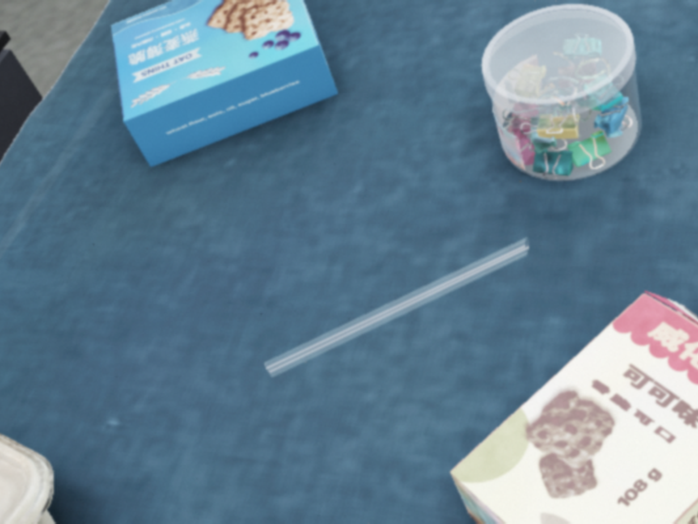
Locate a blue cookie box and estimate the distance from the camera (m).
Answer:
(210, 79), 0.815 m

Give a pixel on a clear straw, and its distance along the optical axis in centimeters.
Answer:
(413, 299), 67.1 centimeters

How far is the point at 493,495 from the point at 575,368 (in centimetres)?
8.3

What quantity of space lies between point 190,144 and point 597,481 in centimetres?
45.4

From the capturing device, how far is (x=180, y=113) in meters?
0.82

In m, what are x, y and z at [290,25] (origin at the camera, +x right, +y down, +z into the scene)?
(-0.046, -0.183, 0.830)

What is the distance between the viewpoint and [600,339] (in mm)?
566

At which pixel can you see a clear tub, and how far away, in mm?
(587,143), 682 mm

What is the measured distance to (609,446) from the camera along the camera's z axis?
1.721ft

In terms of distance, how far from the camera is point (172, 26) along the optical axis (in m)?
0.88

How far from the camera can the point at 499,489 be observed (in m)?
0.53

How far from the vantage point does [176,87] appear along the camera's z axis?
32.32 inches

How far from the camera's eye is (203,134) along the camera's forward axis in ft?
2.75

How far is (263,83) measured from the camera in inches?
32.16

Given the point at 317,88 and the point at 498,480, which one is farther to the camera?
the point at 317,88

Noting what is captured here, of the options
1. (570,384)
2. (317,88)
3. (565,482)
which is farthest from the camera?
(317,88)

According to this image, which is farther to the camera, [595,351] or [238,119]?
[238,119]

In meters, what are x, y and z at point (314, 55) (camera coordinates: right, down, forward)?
(-0.026, -0.156, 0.810)

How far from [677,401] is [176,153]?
461 millimetres

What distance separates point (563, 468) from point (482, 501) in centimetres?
4.3
